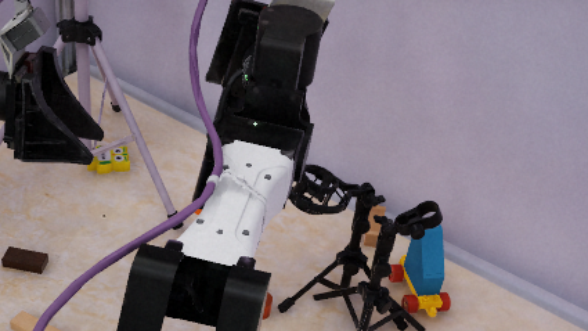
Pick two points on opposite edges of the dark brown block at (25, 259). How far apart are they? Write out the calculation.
Actual size ≈ 6.3 cm
Edges: (4, 255), (47, 264)
Apparent size = √((47 - 4)² + (264 - 255)²) = 44 px
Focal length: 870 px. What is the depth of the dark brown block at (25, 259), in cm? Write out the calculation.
Distance from the camera = focal length · actual size / apparent size = 870 · 6.3 / 44 = 124.6 cm
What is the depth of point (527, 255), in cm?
129.3
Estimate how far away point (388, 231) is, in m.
1.067
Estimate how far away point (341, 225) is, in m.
1.388
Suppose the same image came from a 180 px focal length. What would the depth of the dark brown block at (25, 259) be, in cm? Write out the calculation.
Distance from the camera = focal length · actual size / apparent size = 180 · 6.3 / 44 = 25.8 cm
